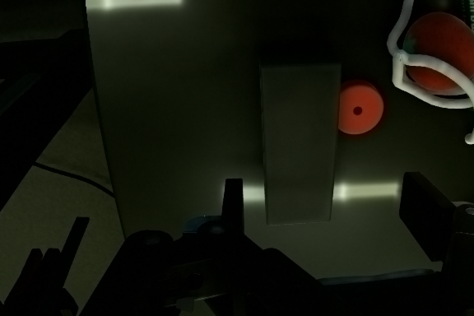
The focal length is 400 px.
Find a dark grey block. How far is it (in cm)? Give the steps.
Position in the image: (296, 152)
Opposite edges: (262, 138), (338, 135)
Apparent span = √((338 - 262)² + (138 - 135)²) = 76 px
Physical span ≈ 4.7 cm
Depth = focal length · physical span / apparent span = 400 · 4.7 / 76 = 24.7 cm
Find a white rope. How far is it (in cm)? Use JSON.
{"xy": [399, 76], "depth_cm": 21.2}
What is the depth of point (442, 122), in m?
0.267
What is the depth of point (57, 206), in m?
1.265
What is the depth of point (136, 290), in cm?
8.5
